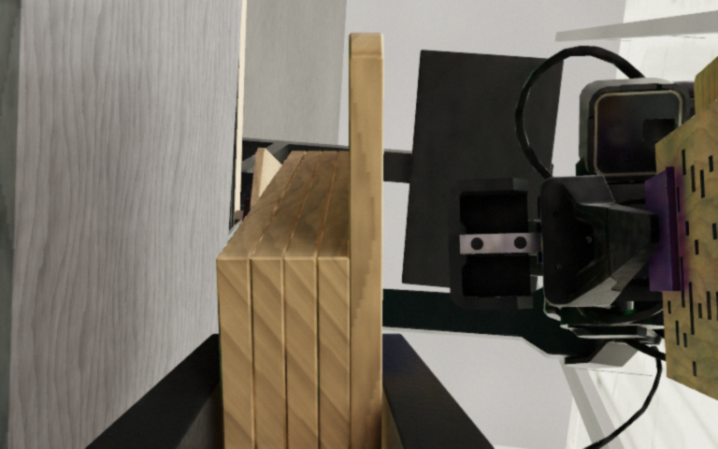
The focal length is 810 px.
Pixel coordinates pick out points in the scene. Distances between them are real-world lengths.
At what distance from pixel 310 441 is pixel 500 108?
201.0 centimetres

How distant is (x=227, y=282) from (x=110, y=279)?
10.4 cm

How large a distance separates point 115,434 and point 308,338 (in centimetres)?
2.5

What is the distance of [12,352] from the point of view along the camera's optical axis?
147mm

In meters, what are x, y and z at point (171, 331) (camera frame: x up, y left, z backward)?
(-0.032, 0.056, -0.243)

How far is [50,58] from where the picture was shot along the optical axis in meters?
0.15

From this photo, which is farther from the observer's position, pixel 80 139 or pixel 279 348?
pixel 80 139

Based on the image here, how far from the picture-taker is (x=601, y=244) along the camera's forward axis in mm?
343

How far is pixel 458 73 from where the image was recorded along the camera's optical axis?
204.1 centimetres

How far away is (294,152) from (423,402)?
0.11 metres

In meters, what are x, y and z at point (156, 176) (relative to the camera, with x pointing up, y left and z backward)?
(0.013, 0.055, -0.217)

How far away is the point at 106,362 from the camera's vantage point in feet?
0.63

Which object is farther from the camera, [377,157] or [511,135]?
[511,135]

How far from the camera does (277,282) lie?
0.315ft

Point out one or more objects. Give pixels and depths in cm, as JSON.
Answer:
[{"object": "purple bar", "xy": [658, 263], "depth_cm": 30.5}]

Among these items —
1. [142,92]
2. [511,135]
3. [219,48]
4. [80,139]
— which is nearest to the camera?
[80,139]

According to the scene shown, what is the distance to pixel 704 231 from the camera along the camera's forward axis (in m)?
0.26

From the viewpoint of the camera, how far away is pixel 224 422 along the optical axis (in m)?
0.10
